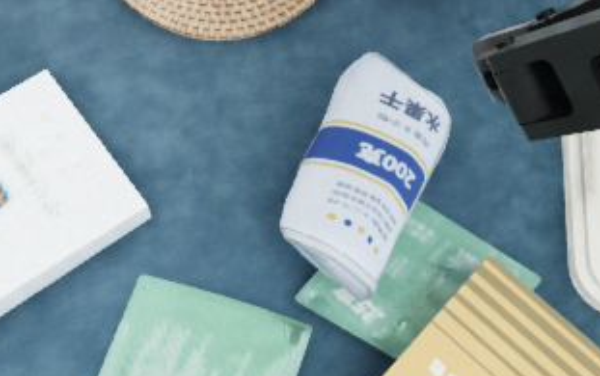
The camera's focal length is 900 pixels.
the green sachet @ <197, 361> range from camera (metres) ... 0.465
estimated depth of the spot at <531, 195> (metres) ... 0.517
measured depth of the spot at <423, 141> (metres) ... 0.472
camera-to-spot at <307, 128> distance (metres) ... 0.532
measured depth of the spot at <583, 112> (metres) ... 0.205
